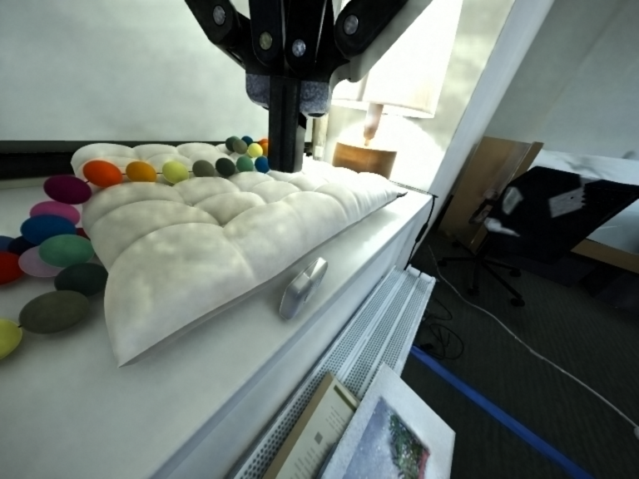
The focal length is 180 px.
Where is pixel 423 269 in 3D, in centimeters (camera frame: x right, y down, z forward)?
(82.7, 24.1, 146.4)

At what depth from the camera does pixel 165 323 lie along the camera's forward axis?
10.8 centimetres

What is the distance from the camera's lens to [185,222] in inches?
6.65

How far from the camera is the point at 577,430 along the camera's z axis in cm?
73.2

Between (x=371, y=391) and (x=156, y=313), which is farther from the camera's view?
(x=371, y=391)

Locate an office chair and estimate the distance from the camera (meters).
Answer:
(475,292), 1.255 meters

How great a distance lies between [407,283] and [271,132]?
538 millimetres

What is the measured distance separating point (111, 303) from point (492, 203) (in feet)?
5.10

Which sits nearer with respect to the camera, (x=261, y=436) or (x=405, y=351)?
(x=261, y=436)

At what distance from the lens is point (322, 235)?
0.21 metres

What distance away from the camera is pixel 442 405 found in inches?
29.26

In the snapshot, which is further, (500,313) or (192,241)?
(500,313)

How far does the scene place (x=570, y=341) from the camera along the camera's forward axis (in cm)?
107.9

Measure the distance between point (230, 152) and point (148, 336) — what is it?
1.364ft

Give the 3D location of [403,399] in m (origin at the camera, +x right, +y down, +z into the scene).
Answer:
(0.120, 0.230, 0.266)

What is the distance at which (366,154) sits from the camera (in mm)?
418

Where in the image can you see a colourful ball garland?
[48,240]

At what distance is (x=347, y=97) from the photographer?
0.34m

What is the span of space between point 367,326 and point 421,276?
262 mm

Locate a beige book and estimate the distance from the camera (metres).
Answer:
(304, 438), 0.213 metres
